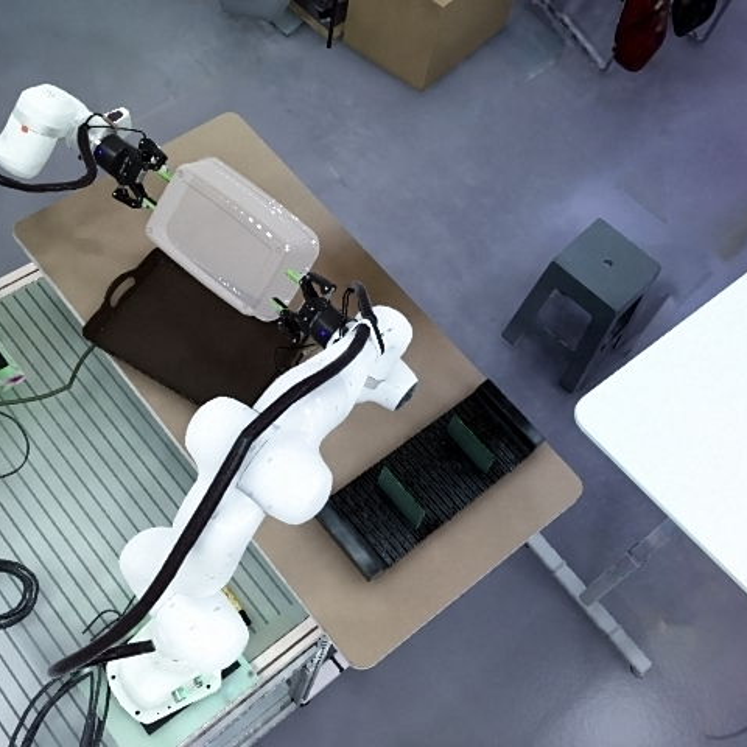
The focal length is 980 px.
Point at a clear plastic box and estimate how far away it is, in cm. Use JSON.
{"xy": [196, 213], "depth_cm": 191.3}
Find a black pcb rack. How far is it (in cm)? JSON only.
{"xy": [354, 506], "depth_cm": 189.6}
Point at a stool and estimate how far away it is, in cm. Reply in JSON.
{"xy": [610, 291], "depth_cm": 291.2}
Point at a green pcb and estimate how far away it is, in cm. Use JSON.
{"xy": [396, 489], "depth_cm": 187.7}
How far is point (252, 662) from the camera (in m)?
1.878
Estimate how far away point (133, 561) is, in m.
1.530
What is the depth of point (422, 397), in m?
2.067
